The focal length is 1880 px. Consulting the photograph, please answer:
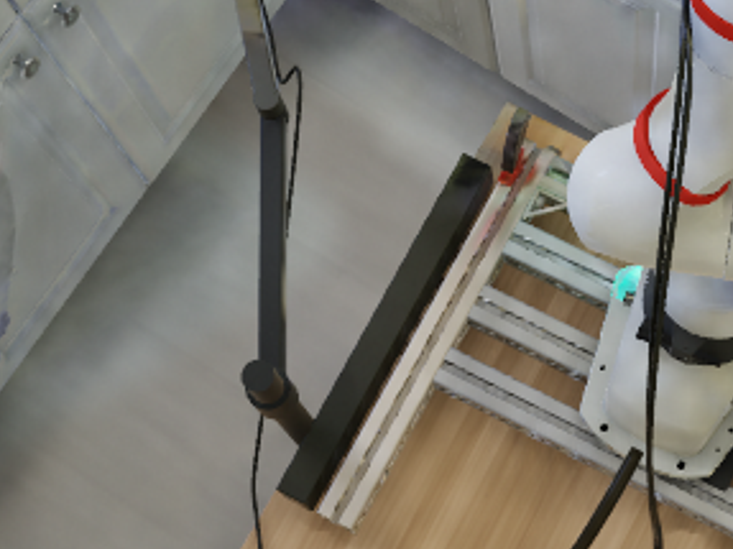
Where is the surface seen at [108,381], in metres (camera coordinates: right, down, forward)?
(-0.376, 0.157, 2.795)

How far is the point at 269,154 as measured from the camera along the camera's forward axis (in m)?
1.692

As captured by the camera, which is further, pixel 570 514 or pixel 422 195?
pixel 422 195

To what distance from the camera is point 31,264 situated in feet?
8.396

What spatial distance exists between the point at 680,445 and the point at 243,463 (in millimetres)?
1144

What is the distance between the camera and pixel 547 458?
70.31 inches

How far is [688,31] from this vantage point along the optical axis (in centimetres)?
126.3

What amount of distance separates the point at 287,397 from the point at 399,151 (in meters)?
1.254

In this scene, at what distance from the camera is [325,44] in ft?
9.503

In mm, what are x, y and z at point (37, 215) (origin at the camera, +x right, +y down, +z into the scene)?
(-427, -76, 2492)

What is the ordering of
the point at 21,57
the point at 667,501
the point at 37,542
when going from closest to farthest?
the point at 667,501 → the point at 21,57 → the point at 37,542

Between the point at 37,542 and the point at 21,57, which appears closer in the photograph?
the point at 21,57

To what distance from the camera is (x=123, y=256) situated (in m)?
2.844

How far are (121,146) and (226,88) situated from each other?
331mm

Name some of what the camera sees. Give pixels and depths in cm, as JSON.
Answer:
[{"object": "cabinet door", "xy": [19, 121], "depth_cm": 231.3}]

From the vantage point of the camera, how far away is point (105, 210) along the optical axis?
2.685m

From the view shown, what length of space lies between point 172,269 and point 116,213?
160 mm

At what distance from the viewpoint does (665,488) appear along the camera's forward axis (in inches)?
67.94
